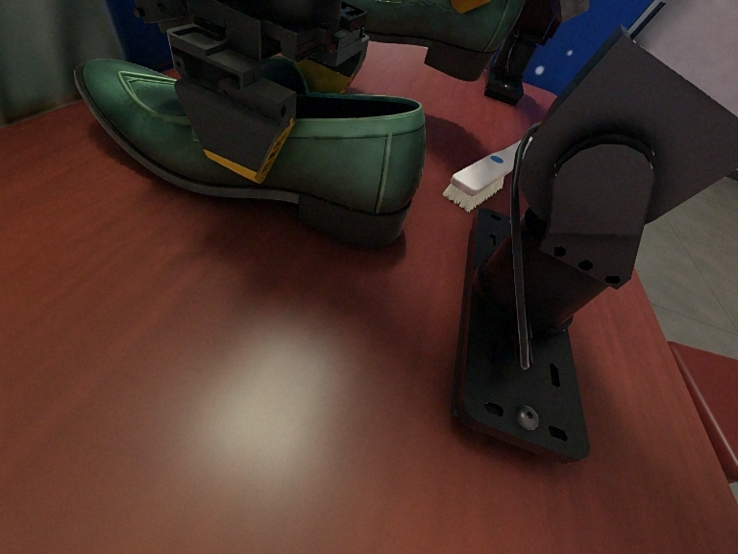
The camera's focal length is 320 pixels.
(1) Check which of the spot at (570,238) and the white shoe brush located at (471,179) is farther from the camera.
Solution: white shoe brush located at (471,179)
(2) the spot at (599,543) or the spot at (639,55) nearer to camera
Solution: spot at (639,55)
(3) Ranking the spot at (708,88) and the spot at (191,279) by distance from the camera, which comes out farther?
Solution: spot at (191,279)
(4) What's the z-distance of the spot at (587,238) from the camera? (in centimeters) Number only.
Solution: 14.2
(5) How far back from the lens is the spot at (299,81)? (in centimeters) Number only.
Solution: 24.7
